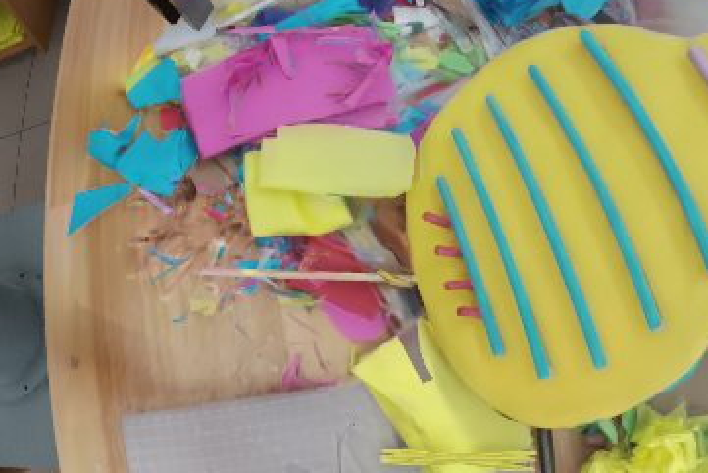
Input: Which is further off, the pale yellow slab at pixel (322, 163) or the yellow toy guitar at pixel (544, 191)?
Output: pale yellow slab
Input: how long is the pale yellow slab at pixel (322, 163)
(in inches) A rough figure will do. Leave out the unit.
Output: 4
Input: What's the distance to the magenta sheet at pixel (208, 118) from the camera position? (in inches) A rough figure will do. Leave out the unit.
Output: 14
